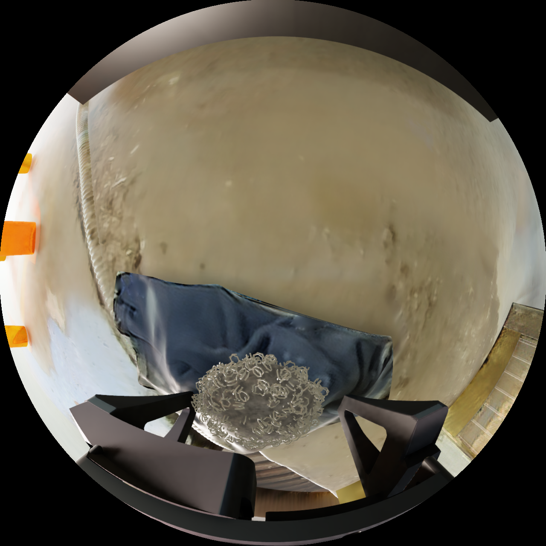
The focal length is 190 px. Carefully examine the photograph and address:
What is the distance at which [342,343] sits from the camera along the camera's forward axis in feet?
0.301

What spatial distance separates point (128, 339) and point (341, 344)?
138mm

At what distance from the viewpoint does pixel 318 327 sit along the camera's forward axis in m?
0.095

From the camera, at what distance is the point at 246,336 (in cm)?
9.2

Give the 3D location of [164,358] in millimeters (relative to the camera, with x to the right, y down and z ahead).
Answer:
(-67, 52, 94)

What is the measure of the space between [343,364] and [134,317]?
0.434 feet

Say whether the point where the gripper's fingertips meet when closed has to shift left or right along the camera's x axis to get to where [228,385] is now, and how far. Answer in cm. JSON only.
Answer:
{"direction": "left", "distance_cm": 1.7}

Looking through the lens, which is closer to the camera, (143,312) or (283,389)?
(283,389)

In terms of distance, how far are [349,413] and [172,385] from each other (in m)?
0.120

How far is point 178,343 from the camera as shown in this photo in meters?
0.094

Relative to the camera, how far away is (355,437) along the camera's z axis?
73 millimetres

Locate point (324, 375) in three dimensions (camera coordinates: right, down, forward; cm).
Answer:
(2.8, 5.6, 9.0)

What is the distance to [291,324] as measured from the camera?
0.321ft

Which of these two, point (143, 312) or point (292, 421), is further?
point (143, 312)

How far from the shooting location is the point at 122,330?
0.325 feet

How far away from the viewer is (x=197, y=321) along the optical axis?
0.098 meters

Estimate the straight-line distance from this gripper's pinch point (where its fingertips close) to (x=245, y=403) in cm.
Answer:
4.1

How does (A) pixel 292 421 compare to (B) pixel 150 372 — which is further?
(B) pixel 150 372

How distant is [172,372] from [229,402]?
1.77 inches

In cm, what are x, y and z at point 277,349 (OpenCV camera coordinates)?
(0.2, 4.1, 9.6)

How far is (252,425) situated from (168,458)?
5.9 cm

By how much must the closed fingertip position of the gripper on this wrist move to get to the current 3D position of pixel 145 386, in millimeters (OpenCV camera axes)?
(-98, 2, 2)

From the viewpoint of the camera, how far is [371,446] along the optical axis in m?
0.064

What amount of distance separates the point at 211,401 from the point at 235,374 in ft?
0.068

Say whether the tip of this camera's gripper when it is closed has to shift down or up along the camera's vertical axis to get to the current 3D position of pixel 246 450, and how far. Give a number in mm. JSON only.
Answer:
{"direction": "down", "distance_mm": 78}
